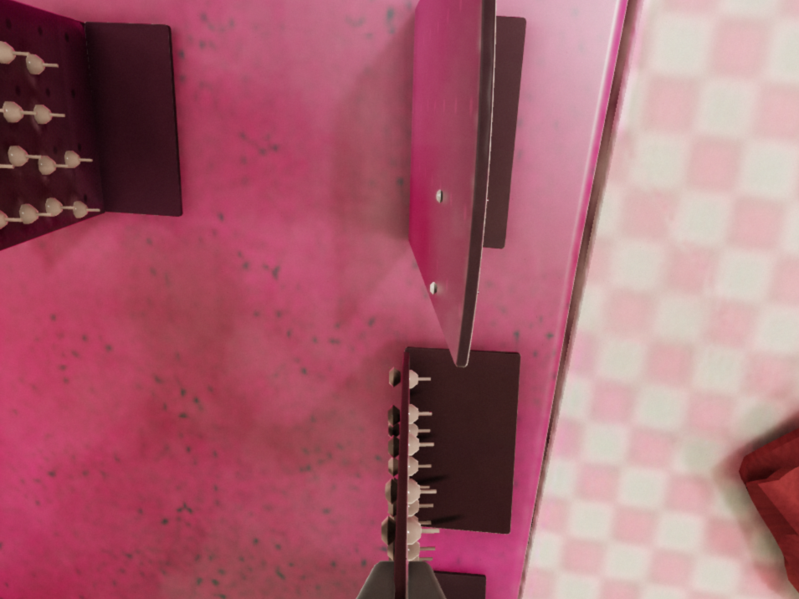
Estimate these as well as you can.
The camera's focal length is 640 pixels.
Is the closest approach of the TCP's axis to the black earring display stand at pixel (469, 145) within 36 millimeters? Nope.
From the fingertips, how far forward (along the gripper axis) is the black earring display stand at pixel (469, 145) (millimeters)? Leave out the unit. 10
